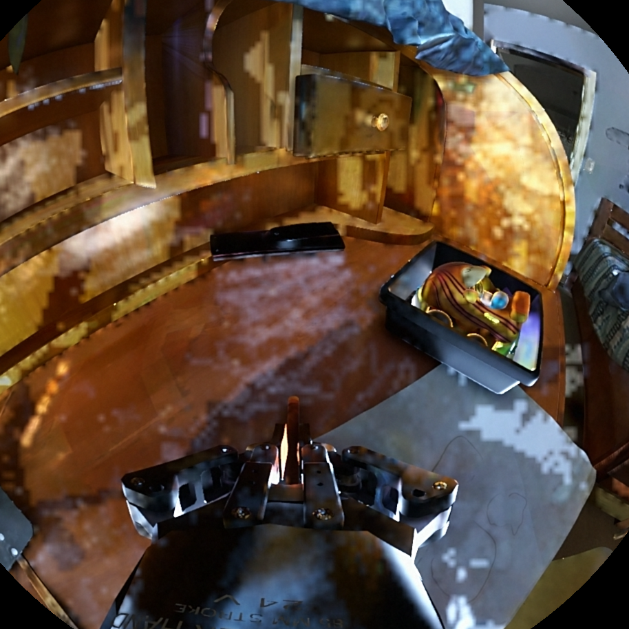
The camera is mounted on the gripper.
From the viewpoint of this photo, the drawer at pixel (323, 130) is 216 mm away.
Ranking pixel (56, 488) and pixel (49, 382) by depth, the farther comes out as pixel (49, 382).
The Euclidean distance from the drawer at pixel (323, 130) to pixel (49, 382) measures 382 mm.
